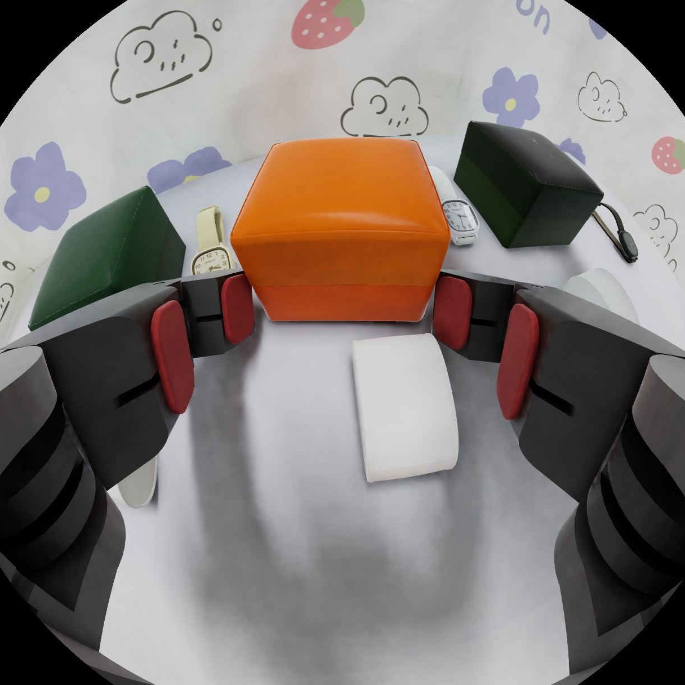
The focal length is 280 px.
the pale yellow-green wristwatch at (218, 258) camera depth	18.3 cm.
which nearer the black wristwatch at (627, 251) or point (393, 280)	Point (393, 280).
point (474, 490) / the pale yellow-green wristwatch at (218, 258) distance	22.5 cm.
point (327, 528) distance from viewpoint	13.1 cm.
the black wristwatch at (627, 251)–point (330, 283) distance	35.5 cm.
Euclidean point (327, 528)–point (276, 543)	3.1 cm.
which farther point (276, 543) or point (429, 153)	Point (429, 153).
